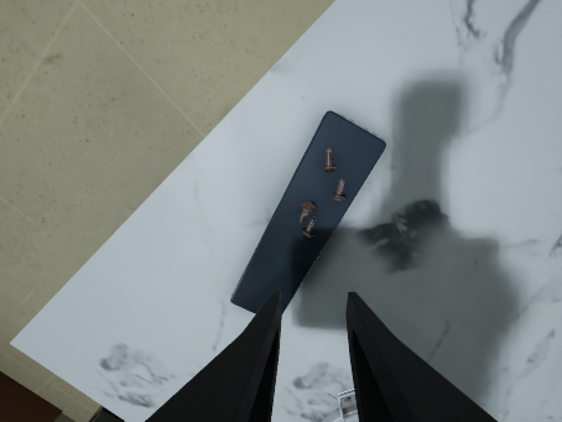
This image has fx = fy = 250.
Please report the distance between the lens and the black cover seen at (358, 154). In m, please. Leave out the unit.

0.118

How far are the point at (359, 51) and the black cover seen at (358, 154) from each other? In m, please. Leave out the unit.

0.045

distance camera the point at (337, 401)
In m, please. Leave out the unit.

0.181

